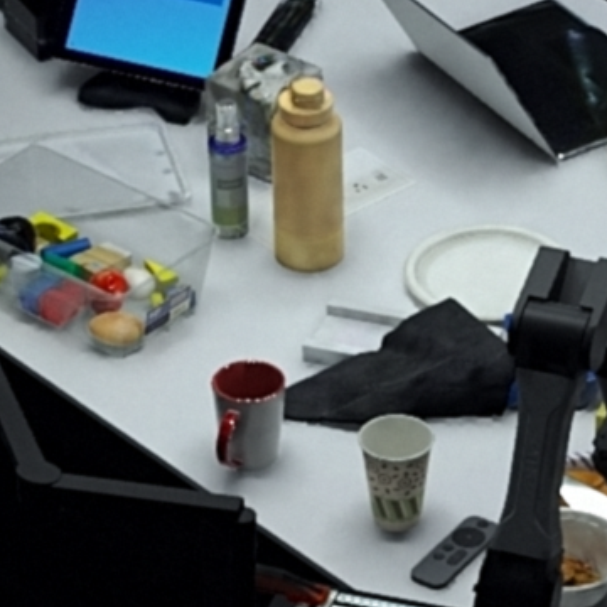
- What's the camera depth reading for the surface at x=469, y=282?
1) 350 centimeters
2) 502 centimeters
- 2
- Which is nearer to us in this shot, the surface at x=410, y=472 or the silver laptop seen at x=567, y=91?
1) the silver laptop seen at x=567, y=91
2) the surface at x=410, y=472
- 2
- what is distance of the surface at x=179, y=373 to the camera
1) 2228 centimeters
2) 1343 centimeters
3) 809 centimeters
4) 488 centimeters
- 4
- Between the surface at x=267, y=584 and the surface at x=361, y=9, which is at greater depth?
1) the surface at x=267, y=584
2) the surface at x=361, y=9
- 2
